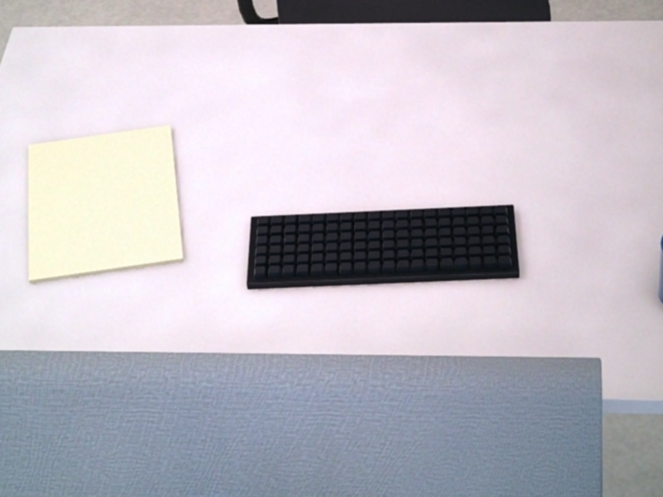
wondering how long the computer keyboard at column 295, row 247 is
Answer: 0.36 metres
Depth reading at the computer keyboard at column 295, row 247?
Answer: 2.41 metres
